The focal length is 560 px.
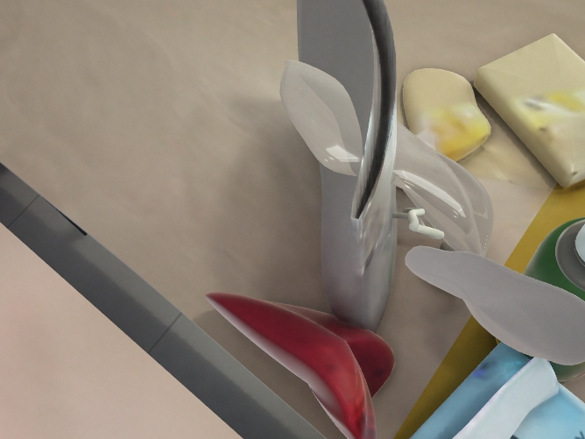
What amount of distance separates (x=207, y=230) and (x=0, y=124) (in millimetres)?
336

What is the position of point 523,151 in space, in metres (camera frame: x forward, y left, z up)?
(0.557, -0.217, 0.065)

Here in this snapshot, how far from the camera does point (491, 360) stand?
1.397 ft

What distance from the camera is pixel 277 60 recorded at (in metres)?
0.663

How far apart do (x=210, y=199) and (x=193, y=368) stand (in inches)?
30.79

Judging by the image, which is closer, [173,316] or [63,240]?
[173,316]

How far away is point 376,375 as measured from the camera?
0.459 metres

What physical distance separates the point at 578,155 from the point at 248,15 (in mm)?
411

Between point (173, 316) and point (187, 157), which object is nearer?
point (187, 157)

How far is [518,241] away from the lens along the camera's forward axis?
51.6 cm

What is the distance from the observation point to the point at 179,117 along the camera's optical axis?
64.5 centimetres

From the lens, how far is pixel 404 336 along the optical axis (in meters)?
0.491

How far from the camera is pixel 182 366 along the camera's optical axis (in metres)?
1.273

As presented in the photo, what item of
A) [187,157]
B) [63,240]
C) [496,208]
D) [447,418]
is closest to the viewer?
[447,418]

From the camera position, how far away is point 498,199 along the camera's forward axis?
0.538m

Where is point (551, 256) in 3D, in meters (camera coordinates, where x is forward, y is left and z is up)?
(0.347, -0.151, -0.022)

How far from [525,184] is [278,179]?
232mm

